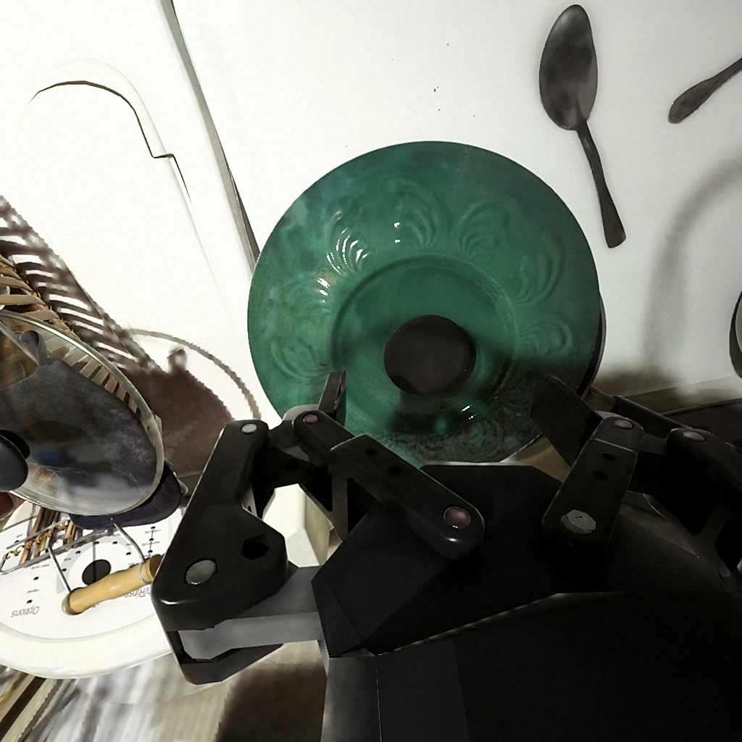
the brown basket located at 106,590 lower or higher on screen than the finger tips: lower
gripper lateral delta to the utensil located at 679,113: right 8.2 in
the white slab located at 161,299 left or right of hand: left
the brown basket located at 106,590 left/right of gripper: left
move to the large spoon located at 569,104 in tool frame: right 4.7 in, up 5.8 in, forward 7.0 in
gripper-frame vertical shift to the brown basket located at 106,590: down 10.2 in
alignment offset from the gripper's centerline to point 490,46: right 2.1 in, up 7.2 in
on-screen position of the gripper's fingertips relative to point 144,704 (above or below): above
